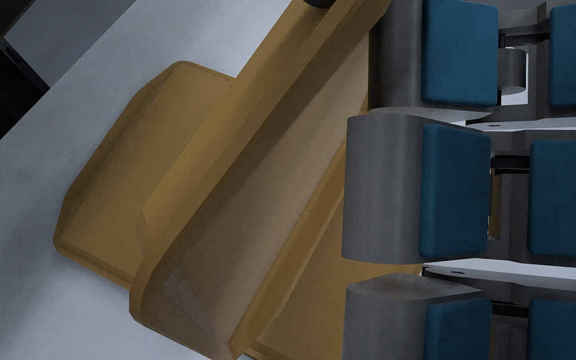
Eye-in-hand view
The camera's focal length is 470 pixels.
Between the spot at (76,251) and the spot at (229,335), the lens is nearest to the spot at (229,335).
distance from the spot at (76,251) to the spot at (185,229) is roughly 55.0 centimetres
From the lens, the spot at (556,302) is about 8.8 centimetres away.
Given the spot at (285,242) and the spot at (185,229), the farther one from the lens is the spot at (285,242).
